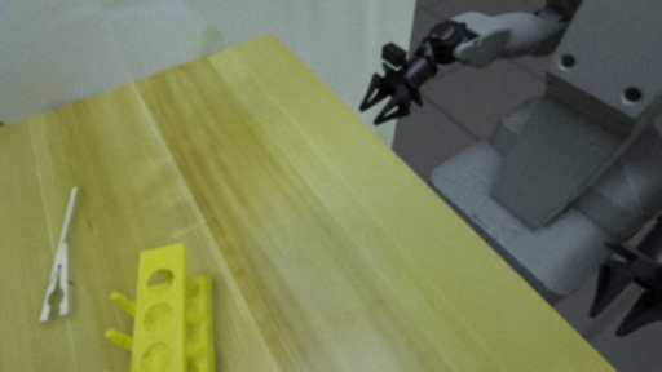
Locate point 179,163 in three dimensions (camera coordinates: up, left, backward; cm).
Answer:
(3.3, 22.1, -50.3)

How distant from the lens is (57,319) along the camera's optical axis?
372 mm

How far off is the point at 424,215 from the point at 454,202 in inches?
26.01

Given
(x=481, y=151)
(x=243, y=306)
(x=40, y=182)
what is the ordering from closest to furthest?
(x=243, y=306)
(x=40, y=182)
(x=481, y=151)

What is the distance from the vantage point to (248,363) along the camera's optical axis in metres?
0.34

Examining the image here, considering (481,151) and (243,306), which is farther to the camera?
(481,151)

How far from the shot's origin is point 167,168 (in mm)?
498

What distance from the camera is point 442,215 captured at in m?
0.44

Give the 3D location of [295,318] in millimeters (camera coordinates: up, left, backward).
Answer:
(-141, 38, -369)

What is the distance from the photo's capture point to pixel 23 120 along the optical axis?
0.56m

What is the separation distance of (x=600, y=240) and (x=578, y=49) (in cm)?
61.2

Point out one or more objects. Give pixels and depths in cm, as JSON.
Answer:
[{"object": "wooden test tube holder", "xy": [61, 277], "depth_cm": 39.0}, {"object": "yellow test tube rack", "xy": [189, 311], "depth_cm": 36.6}]

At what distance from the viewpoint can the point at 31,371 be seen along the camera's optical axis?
34.2cm

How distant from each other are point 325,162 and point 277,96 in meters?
0.17

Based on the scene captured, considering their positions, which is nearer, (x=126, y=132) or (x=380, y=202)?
(x=380, y=202)

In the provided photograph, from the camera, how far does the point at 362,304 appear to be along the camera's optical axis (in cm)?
37.7

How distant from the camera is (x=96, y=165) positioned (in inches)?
19.80

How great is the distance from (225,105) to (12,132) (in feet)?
1.09
